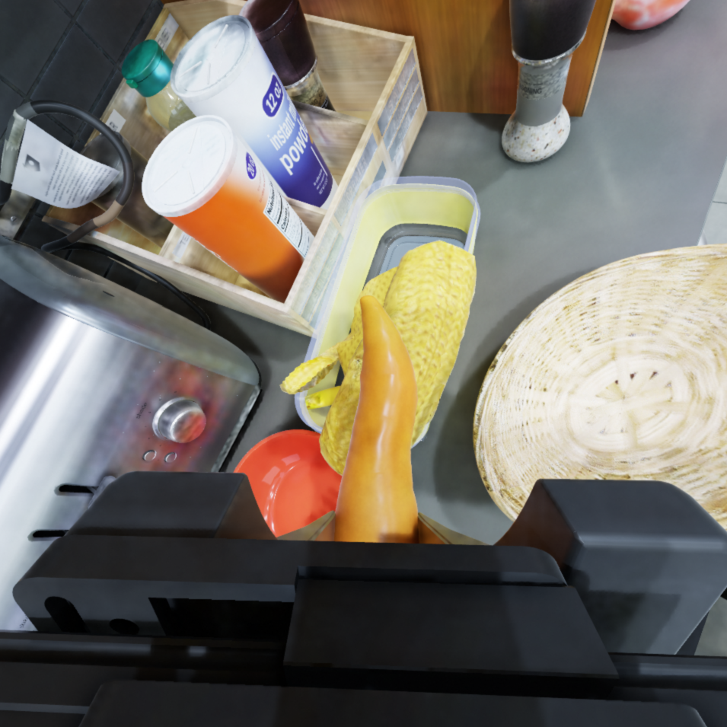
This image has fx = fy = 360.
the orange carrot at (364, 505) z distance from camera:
13.5 cm.
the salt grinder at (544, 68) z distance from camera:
27.9 cm.
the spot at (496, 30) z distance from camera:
31.4 cm.
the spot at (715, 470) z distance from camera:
23.9 cm.
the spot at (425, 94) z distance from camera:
40.0 cm.
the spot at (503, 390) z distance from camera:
27.0 cm.
